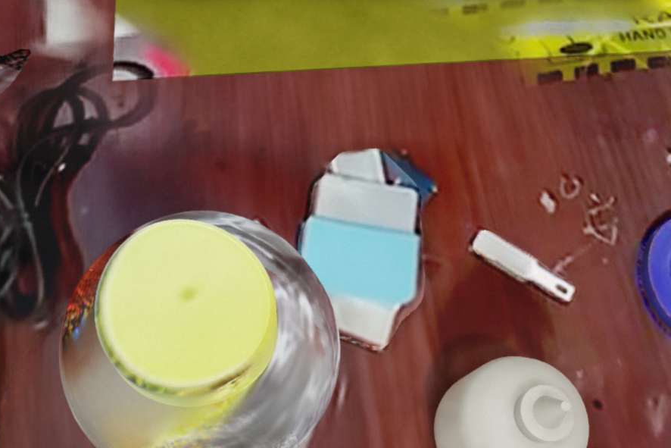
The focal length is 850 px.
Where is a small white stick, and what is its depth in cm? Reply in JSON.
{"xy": [510, 260], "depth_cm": 30.7}
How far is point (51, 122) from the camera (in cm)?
31.7
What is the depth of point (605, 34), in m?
0.35
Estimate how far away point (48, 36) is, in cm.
33.1
